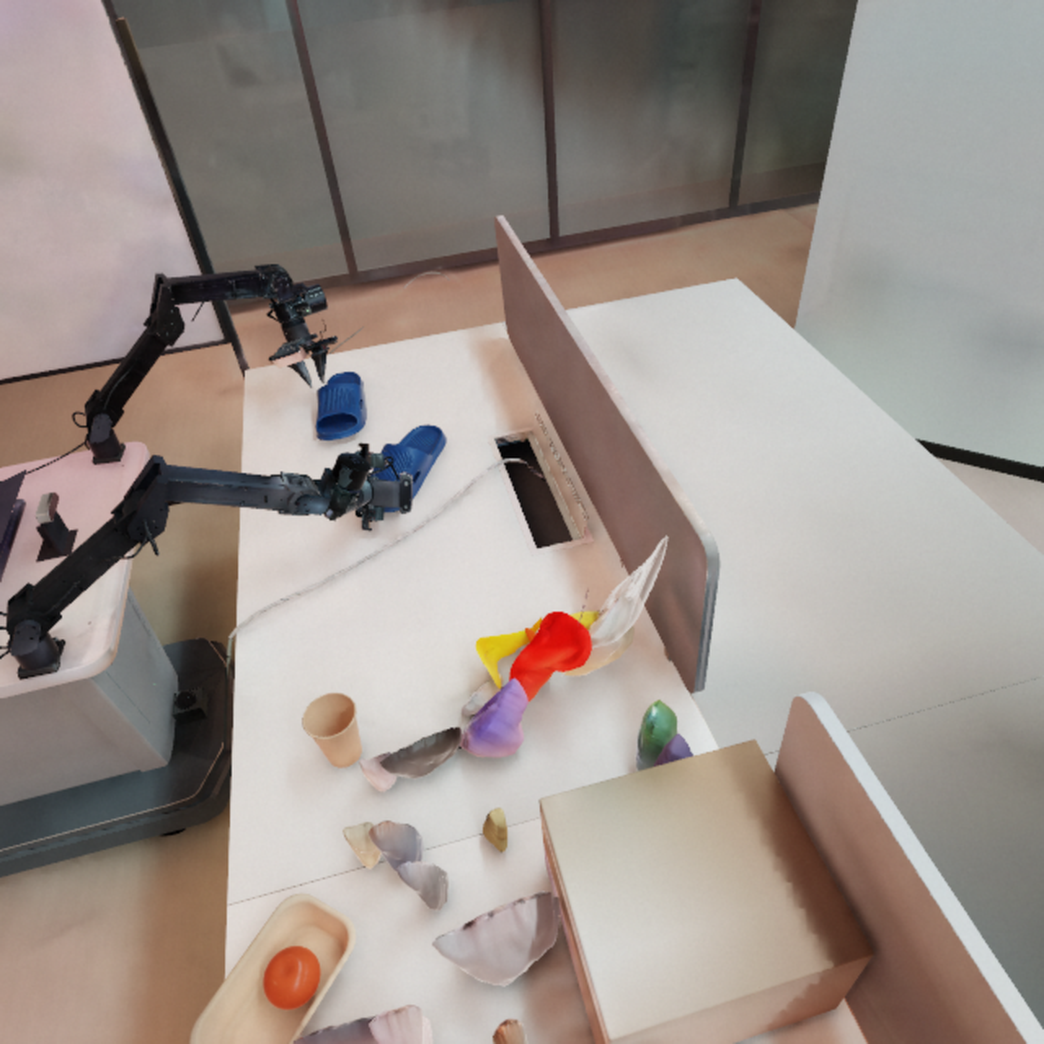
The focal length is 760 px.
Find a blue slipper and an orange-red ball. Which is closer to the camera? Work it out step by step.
Blue slipper: at (341, 415), depth ≈ 180.6 cm
Orange-red ball: at (294, 968), depth ≈ 88.7 cm
Compare the depths: 88.7 < 180.6
Closer: orange-red ball
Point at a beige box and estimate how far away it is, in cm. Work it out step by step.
Location: (744, 899)
Edges: (566, 940), (826, 867)
Size in the image = sqrt((826 - 566)^2 + (940 - 867)^2) = 270 px
Physical size ≈ 29.2 cm
Distance = focal length * physical size / size in the image = 760 * 29.2 / 270 = 82.2 cm
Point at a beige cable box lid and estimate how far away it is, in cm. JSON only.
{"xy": [550, 455], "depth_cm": 161.7}
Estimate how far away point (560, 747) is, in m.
1.136
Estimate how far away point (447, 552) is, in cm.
146.1
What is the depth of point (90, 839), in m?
1.769
